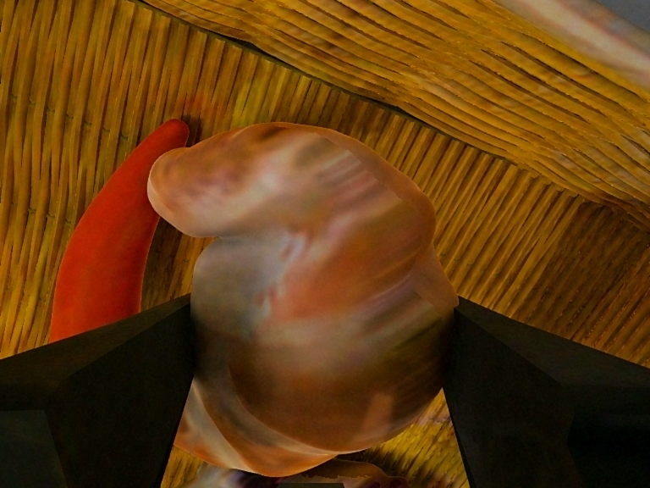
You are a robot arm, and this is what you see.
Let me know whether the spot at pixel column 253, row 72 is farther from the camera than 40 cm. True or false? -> False.
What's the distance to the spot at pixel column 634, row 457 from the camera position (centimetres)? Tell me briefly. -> The camera is 7.7 cm from the spot at pixel column 634, row 457.
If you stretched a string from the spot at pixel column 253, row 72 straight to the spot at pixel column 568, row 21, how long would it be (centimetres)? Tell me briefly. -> roughly 9.2 cm
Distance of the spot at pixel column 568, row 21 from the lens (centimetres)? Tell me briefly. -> 10.6 cm.
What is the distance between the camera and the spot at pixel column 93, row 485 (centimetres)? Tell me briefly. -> It's 9.3 cm away.
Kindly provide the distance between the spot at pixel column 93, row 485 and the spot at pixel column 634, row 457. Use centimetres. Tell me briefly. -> 8.6 cm
